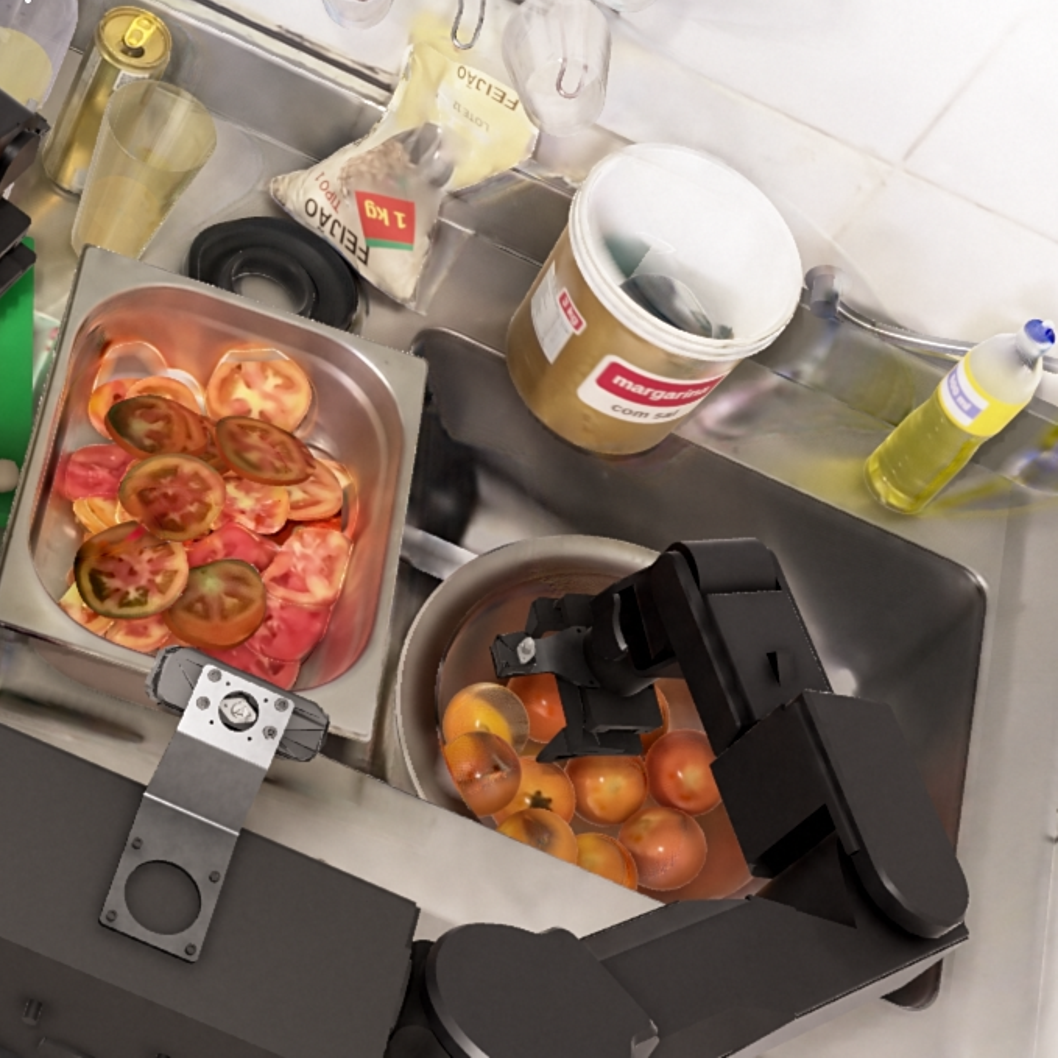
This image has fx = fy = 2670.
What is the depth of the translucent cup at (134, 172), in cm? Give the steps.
True size ≈ 7.2 cm
Opposite edges: (92, 161), (188, 187)
Size in the image = √((188 - 92)² + (187 - 161)²) = 99 px
Distance from the camera = focal length × true size / size in the image = 2670 × 7.2 / 99 = 194.2 cm
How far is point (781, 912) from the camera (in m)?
1.550
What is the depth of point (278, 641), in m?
1.841
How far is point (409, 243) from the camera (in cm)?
205.1
